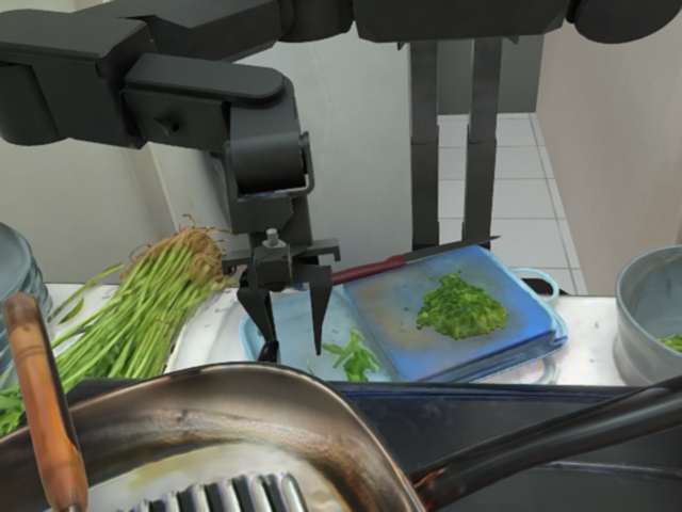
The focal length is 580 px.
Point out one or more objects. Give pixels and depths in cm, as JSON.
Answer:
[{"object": "green leaf sprig", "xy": [355, 345], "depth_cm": 58.9}, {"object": "loose green stem", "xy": [112, 269], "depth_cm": 74.2}, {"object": "knife", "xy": [422, 254], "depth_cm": 65.8}, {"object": "cutting board", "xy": [428, 361], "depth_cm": 53.2}, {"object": "wooden handled utensil", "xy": [57, 452], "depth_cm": 28.4}]

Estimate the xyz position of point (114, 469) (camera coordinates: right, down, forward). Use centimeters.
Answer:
(-13.0, 12.3, 33.1)

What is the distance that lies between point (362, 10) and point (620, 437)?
0.619 m

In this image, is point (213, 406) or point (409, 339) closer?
point (213, 406)

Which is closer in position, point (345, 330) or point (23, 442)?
point (23, 442)

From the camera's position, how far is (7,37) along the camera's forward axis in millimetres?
529

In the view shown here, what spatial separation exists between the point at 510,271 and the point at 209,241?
14.60 inches

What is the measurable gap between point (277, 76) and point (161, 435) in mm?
320

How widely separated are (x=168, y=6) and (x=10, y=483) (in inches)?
20.03

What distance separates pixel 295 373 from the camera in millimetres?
323

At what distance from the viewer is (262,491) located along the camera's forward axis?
1.016 ft

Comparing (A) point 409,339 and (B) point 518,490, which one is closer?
(B) point 518,490

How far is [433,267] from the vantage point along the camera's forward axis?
643 millimetres

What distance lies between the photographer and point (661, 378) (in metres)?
0.492

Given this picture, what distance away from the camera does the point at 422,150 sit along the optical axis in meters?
0.965

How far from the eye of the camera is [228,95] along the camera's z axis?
50.4 centimetres

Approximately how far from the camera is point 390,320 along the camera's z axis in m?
0.581

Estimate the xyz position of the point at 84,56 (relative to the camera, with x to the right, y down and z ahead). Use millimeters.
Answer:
(-225, -175, 505)
